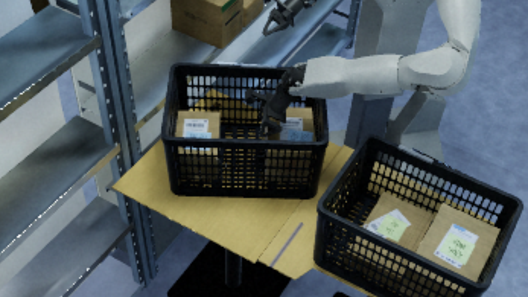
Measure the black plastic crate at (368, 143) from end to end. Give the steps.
Real size ≈ 47.9 cm
Endpoints: (327, 187), (495, 271)
Size in the image = √((495 - 327)² + (271 - 187)²) = 188 px
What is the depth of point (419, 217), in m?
1.927
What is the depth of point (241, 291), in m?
2.681
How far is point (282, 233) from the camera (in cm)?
197.6
